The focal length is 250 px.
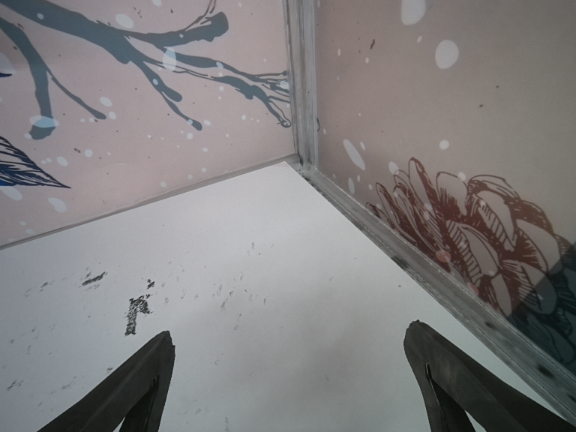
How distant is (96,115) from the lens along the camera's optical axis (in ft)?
1.265

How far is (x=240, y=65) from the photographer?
1.398ft

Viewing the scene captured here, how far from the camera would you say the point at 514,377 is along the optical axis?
0.197m

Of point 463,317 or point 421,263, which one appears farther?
point 421,263

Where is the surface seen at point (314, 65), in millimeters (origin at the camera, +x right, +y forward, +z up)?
(46, 432, 258)

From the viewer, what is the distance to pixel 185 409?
20.1 cm

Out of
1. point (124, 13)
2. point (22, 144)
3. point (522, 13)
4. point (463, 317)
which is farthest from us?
point (22, 144)

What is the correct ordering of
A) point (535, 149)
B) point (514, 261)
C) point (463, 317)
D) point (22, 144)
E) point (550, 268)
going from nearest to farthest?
point (535, 149)
point (550, 268)
point (514, 261)
point (463, 317)
point (22, 144)

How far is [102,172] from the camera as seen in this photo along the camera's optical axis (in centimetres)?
42.8

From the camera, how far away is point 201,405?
0.663 ft

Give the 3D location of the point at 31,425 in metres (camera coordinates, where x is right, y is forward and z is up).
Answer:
(-0.206, 0.202, -0.168)

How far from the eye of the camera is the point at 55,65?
0.338m

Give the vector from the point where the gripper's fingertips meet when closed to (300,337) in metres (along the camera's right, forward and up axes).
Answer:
(0.011, 0.140, -0.067)

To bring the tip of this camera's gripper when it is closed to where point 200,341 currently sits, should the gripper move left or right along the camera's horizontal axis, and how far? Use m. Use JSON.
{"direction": "left", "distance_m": 0.085}

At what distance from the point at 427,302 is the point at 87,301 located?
14.68 inches

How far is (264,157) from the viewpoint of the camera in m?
0.537

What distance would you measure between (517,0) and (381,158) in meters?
0.201

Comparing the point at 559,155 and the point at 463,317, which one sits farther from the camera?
the point at 463,317

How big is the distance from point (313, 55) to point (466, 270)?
0.397m

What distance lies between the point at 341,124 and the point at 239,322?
13.37 inches

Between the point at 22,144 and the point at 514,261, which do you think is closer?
the point at 514,261

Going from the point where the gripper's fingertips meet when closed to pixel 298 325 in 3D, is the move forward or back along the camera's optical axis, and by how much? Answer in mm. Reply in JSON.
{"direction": "forward", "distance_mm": 149}

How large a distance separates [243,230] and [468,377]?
31.5 centimetres

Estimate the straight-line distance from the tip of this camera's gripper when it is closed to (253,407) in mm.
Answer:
148

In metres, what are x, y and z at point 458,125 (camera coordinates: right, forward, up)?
(0.165, 0.244, 0.088)

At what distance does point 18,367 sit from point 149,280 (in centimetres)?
12.8

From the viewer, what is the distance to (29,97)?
34.5 cm
